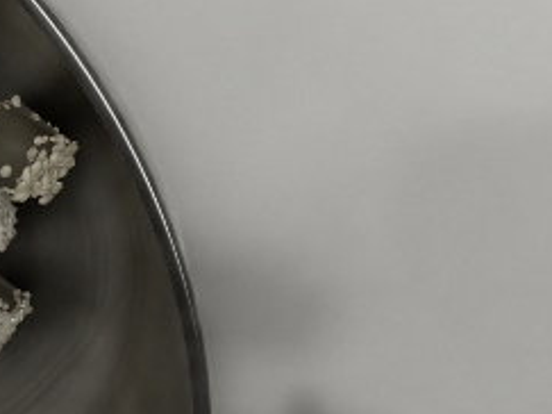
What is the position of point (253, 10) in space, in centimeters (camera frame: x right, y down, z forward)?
(-0.6, -4.7, 23.2)

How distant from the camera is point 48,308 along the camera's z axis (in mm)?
253

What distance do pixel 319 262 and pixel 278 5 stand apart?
6.5cm

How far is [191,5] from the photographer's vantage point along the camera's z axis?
234 mm

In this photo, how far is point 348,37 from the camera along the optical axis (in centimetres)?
23.1

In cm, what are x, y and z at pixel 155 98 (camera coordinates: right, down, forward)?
(-3.1, -2.7, 24.1)

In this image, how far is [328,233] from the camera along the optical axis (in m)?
0.24

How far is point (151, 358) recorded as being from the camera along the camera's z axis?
23.4 cm

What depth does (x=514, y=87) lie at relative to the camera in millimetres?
229

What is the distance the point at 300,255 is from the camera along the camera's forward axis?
0.25m

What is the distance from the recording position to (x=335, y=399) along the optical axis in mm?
256

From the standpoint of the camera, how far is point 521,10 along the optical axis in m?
0.22

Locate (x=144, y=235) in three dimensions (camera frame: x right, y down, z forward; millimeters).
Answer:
(-32, 7, 231)
